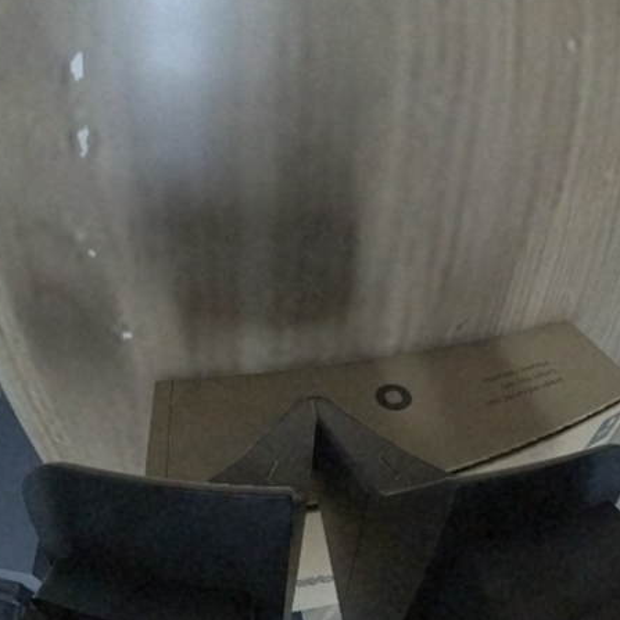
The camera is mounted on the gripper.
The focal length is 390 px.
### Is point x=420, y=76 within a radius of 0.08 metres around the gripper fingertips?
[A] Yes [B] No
B

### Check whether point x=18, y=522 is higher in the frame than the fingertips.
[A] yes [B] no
B

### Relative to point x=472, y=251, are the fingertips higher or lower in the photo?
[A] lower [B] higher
A

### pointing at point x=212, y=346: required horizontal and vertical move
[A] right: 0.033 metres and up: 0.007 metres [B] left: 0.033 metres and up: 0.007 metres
B

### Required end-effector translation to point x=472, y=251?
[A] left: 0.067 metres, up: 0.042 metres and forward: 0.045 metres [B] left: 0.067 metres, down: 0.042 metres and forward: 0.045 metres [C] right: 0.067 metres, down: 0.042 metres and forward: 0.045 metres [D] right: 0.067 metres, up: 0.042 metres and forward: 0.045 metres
D

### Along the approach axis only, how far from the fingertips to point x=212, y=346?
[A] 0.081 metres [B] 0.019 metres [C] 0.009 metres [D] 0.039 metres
D

